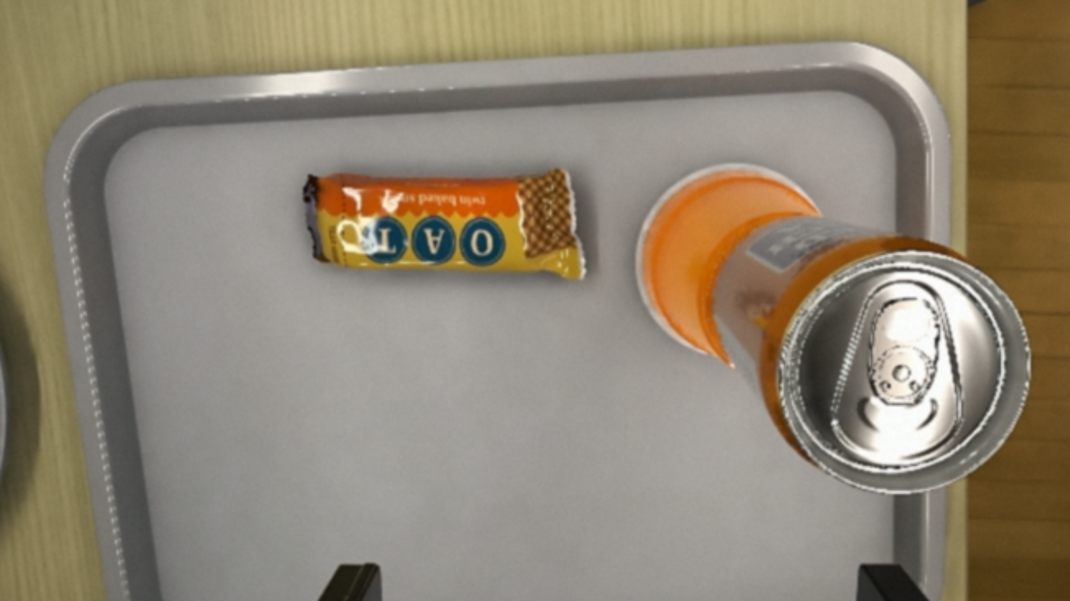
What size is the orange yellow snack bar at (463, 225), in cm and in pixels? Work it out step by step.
True size ≈ 12.5 cm
Edges: (308, 229), (575, 223)
Size in pixels = √((575 − 308)² + (229 − 223)²) = 267 px
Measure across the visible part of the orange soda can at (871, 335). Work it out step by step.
True size ≈ 5.5 cm
Edges: (839, 480), (894, 233)
Size in pixels = √((894 − 839)² + (480 − 233)²) = 253 px
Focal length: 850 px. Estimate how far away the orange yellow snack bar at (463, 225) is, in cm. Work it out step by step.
Depth = focal length × true size / size in pixels = 850 × 12.5 / 267 = 39.8 cm
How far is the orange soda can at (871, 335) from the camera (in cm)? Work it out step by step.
Depth = focal length × true size / size in pixels = 850 × 5.5 / 253 = 18.5 cm
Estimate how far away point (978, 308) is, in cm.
18.4
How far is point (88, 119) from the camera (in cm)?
38.6
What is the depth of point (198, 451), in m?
0.427
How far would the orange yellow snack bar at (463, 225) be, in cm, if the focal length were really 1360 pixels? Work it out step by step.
Depth = focal length × true size / size in pixels = 1360 × 12.5 / 267 = 63.7 cm
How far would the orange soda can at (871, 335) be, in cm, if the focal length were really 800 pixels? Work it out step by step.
Depth = focal length × true size / size in pixels = 800 × 5.5 / 253 = 17.4 cm
